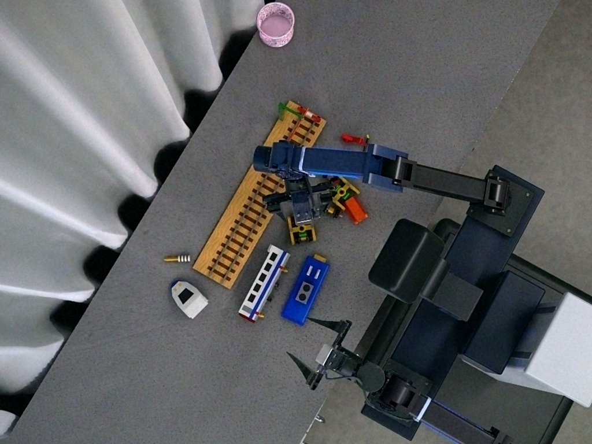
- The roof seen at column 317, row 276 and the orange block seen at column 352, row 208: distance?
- 0.19 m
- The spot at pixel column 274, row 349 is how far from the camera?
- 2.81 m
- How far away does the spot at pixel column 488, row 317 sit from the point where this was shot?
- 2.60 m
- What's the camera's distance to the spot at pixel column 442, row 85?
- 2.88 m
